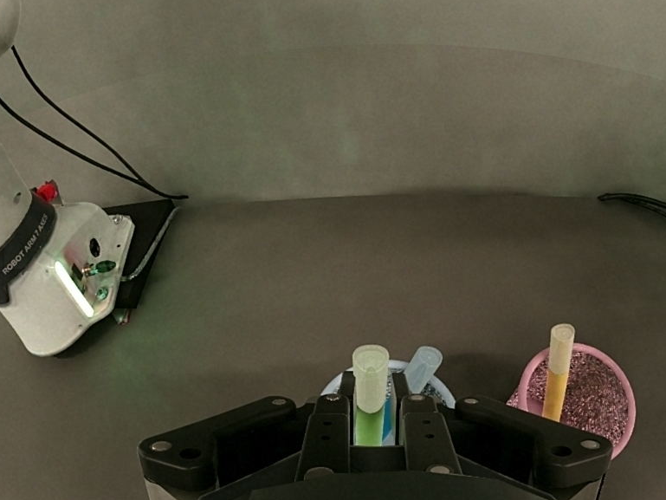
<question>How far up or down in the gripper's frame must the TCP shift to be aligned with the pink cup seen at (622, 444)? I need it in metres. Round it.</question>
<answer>Shift 0.06 m down.</answer>
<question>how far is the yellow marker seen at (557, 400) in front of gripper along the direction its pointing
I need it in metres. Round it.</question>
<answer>It's 0.07 m.</answer>
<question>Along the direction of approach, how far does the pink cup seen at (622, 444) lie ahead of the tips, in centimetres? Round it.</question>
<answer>Roughly 1 cm.</answer>
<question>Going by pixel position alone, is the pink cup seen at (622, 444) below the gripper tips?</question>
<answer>Yes.</answer>
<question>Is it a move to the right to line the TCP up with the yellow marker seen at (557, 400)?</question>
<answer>Yes</answer>
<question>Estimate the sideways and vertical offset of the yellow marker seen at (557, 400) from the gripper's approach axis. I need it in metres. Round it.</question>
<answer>It's 0.14 m right and 0.04 m down.</answer>
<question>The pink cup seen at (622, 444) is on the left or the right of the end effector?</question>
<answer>The answer is right.</answer>
